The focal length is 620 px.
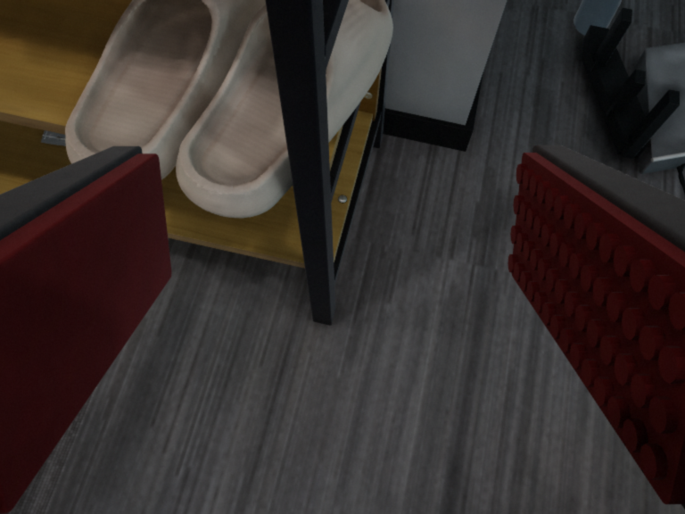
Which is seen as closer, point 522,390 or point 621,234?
point 621,234

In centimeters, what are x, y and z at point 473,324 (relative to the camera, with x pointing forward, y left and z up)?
(80.6, -17.1, -8.8)

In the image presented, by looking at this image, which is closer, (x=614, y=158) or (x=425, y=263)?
(x=425, y=263)

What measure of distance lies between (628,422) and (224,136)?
49.4 centimetres

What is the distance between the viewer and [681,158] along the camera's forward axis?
0.884 m

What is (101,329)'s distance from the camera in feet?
0.250

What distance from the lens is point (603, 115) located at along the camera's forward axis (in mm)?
933

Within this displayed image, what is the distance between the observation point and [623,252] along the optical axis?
0.201 feet

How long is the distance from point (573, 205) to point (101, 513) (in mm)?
759

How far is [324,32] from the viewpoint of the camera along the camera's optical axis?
382 millimetres

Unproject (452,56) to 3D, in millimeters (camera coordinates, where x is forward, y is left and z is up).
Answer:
(761, -136, 247)

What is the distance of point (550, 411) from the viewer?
76.1 cm

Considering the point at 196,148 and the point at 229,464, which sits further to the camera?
the point at 229,464

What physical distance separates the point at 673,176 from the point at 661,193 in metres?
0.956

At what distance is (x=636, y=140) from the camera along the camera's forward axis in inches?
34.06

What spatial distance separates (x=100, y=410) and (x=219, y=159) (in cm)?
40.5

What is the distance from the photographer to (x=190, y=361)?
780mm
